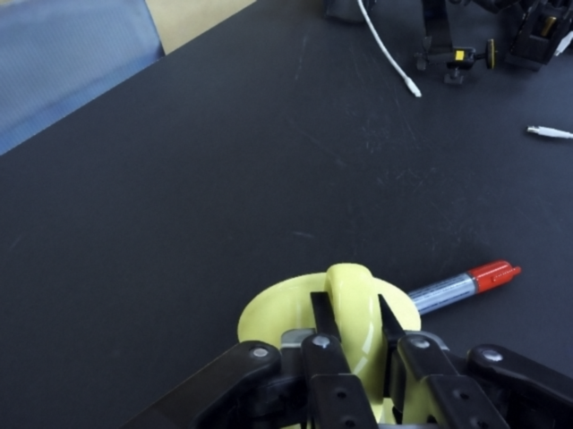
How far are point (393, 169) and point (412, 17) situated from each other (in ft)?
1.202

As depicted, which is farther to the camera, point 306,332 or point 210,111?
point 210,111

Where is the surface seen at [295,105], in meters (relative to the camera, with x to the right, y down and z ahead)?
(0.011, -0.126, 0.484)

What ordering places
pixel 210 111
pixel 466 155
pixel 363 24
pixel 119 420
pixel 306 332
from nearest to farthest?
pixel 306 332, pixel 119 420, pixel 466 155, pixel 210 111, pixel 363 24

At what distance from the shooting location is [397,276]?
331 millimetres

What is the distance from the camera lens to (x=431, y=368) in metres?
0.109

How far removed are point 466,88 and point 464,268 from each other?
28.1 centimetres

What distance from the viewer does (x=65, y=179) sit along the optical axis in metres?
0.393

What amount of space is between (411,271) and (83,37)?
51.2cm

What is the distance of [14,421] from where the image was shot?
0.831 ft

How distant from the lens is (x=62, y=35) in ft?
1.761

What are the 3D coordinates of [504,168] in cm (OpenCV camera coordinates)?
(21.9, -4.6, 42.2)

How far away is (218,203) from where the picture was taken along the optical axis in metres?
0.378

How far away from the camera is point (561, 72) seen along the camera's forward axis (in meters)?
0.553

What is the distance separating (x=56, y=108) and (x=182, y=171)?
27.2 centimetres

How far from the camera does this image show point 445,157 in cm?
43.0

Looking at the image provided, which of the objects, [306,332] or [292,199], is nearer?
[306,332]

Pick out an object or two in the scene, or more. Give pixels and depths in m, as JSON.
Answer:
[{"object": "white usb cables", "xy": [409, 84], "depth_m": 0.511}]
